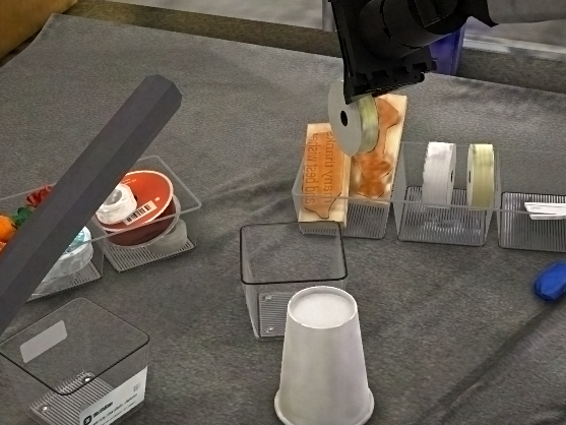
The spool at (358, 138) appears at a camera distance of 1089 millimetres.
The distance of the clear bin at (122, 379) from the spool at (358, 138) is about 321 millimetres.
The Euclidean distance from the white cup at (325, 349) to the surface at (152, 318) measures 258 millimetres.
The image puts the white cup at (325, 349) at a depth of 957 millimetres.
